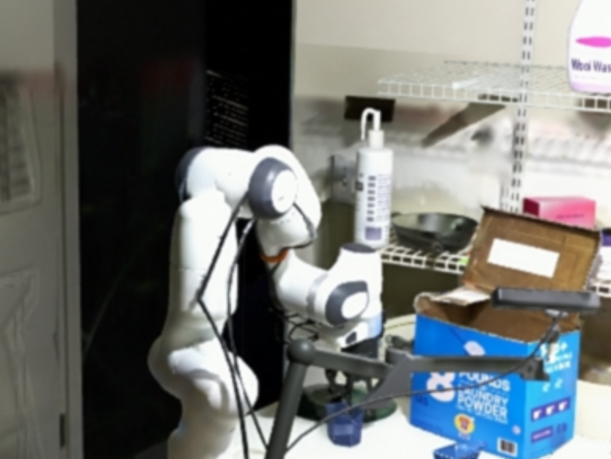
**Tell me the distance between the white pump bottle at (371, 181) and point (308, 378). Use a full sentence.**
Going straight from the white pump bottle at (371, 181) to point (308, 378) covers 0.76 meters.

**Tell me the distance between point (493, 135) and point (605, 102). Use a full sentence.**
Going straight from point (493, 135) to point (605, 102) covers 0.27 meters.

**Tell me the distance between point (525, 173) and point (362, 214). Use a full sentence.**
Going straight from point (525, 173) to point (362, 214) covers 0.42 meters.

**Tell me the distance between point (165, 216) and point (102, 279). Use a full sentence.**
Going straight from point (165, 216) to point (102, 279) covers 0.39 meters.

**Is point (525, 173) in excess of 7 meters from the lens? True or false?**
false

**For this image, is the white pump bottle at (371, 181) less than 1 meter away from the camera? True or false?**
false

